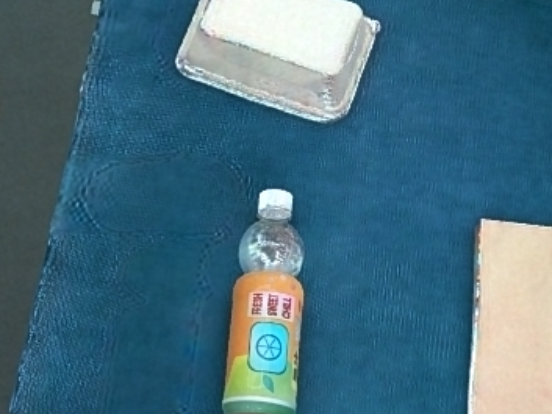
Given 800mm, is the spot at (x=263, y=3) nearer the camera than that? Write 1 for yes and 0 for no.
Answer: 0
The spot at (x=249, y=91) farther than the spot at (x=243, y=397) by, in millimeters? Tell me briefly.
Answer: Just about 161mm.
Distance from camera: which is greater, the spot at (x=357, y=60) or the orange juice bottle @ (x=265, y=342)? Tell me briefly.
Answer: The spot at (x=357, y=60) is further away.
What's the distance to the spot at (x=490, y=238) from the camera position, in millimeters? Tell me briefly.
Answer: The depth is 1103mm.
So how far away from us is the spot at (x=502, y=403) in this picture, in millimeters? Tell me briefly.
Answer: Somewhere near 1060mm.
